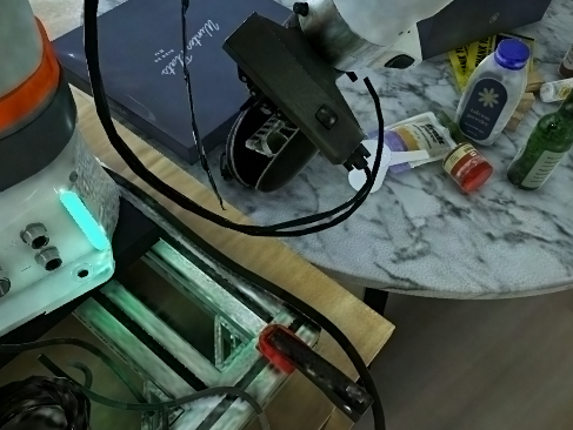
The white bottle at (494, 82) lies at roughly 622 millimetres from the camera.
Pixel (484, 112) lies at roughly 657 millimetres from the camera.
Pixel (161, 243) lies at roughly 468 millimetres from the camera.
The green bottle at (555, 145) lies at roughly 580 millimetres from the camera.
The small jar at (466, 160) lies at roughly 621 millimetres from the camera.
Pixel (193, 411) lies at roughly 384 millimetres from the camera.
